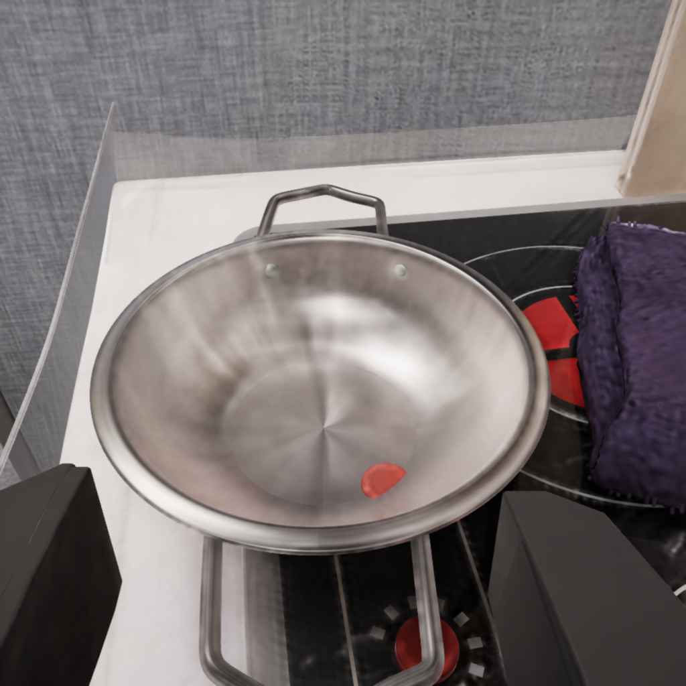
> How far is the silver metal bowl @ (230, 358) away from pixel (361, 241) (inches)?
Looks like 2 in.
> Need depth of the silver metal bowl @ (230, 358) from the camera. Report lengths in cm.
Looks like 17 cm.
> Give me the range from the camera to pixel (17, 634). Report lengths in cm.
Looks like 6 cm.
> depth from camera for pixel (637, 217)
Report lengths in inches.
9 in from the camera.
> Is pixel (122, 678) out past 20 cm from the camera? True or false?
False.
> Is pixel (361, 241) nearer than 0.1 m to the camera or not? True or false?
False.
